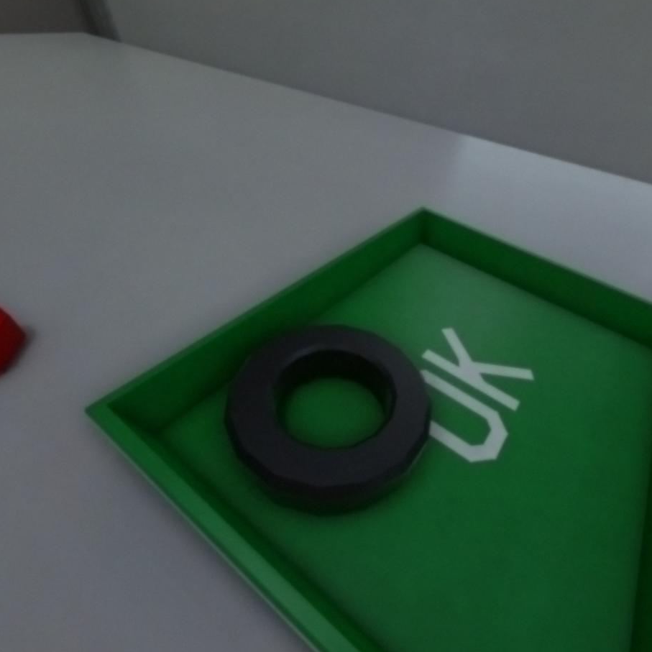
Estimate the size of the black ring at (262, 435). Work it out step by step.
True size ≈ 4.0 cm
Edges: (235, 454), (425, 383)
Size in pixels = √((425 - 235)² + (454 - 383)²) = 203 px
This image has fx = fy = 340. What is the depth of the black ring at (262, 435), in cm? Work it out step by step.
Depth = focal length × true size / size in pixels = 340 × 4.0 / 203 = 6.7 cm
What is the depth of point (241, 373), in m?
0.07
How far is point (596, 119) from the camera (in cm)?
24.3
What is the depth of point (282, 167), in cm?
18.7
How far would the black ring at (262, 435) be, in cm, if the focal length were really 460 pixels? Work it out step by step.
Depth = focal length × true size / size in pixels = 460 × 4.0 / 203 = 9.1 cm
